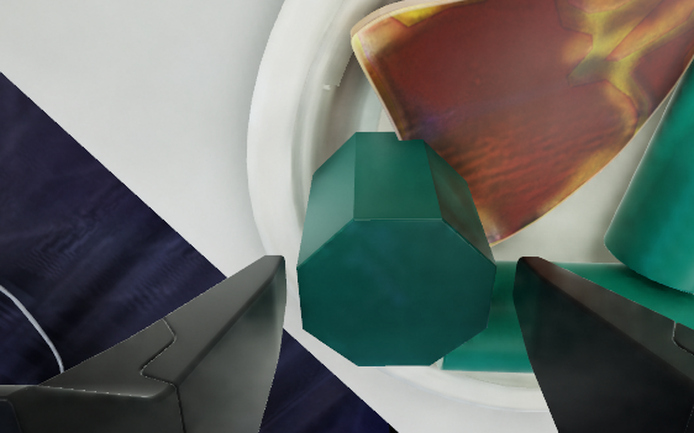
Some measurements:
What's farther from the viewpoint: the surface at <258, 157> or the surface at <377, 233>? Answer: surface at <258, 157>
Which of the surface at <95, 385> and the green eight sided block near <398, 230> is the camera farther from? Answer: green eight sided block near <398, 230>
What's the distance to the surface at <518, 273> from the camera position (millimetres)? Leave out the unit. Answer: 106
